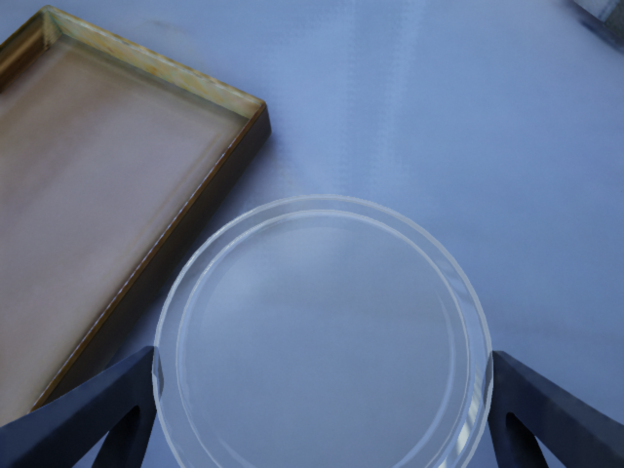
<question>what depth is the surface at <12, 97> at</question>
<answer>0.22 meters</answer>
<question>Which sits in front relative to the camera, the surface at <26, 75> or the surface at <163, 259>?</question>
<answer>The surface at <163, 259></answer>
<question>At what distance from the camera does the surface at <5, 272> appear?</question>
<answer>0.19 meters</answer>
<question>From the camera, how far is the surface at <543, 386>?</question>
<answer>0.09 meters</answer>
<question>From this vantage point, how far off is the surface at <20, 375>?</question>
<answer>0.17 meters</answer>
